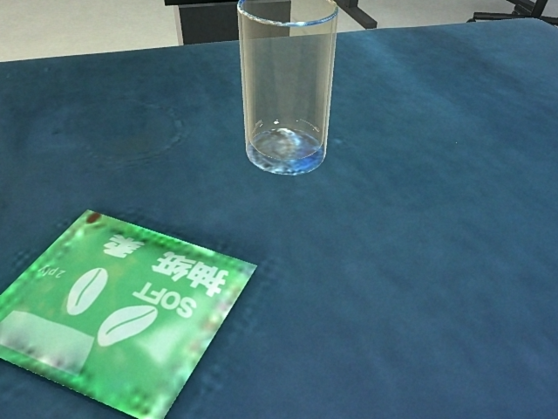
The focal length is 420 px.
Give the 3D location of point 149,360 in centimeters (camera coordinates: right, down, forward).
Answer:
(-5.4, 6.3, 17.4)

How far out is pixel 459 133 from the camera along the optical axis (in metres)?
0.314

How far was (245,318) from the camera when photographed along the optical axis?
0.195 metres

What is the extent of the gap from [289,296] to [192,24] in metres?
0.425

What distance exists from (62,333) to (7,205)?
10.7cm

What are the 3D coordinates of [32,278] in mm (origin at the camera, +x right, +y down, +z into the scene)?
(-121, 34, 204)

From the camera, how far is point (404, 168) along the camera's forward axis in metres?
0.281

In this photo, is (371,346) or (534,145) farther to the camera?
(534,145)

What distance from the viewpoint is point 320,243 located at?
0.230 m

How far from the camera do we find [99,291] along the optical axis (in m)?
0.194

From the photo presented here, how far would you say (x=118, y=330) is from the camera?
180 millimetres

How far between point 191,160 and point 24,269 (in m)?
0.117

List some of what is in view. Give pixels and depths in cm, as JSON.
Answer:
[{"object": "green packet", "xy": [148, 309], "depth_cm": 19.1}, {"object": "clear glass cup", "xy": [289, 145], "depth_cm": 25.5}]

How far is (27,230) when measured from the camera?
0.758 feet

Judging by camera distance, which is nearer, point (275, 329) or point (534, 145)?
point (275, 329)

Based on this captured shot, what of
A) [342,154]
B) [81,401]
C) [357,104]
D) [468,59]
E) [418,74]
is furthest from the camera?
[468,59]

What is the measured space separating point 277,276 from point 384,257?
0.059 m

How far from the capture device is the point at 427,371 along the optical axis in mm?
179
